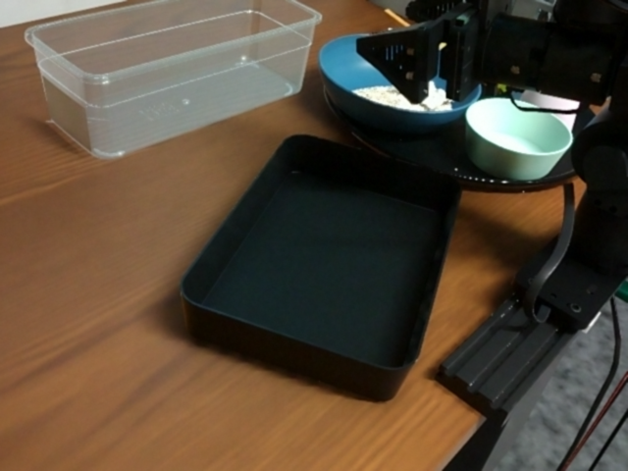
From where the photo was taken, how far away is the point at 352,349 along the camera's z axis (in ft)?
1.701

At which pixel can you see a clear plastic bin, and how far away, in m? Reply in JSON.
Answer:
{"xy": [195, 61], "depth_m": 0.677}

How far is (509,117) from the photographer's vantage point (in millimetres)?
790

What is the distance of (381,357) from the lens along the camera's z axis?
51.6cm

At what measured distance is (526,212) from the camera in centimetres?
70.1

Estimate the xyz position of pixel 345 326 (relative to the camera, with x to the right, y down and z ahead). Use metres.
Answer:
(0.026, 0.074, 0.537)

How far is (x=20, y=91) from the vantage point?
2.491 feet

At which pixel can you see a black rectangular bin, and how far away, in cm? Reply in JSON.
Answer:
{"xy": [353, 273], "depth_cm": 58.8}

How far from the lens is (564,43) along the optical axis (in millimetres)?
513

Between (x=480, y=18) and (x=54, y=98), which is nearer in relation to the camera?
(x=480, y=18)

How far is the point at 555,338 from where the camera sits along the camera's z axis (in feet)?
1.780

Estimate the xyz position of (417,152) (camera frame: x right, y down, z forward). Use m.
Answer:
(0.120, -0.096, 0.758)

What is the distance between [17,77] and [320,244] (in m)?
0.446

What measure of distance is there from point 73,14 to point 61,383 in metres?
0.657

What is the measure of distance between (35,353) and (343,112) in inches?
18.55

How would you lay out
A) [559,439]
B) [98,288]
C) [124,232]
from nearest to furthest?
[98,288] < [124,232] < [559,439]

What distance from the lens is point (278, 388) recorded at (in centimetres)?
48.5

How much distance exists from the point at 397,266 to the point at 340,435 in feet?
0.622

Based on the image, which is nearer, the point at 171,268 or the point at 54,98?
the point at 171,268
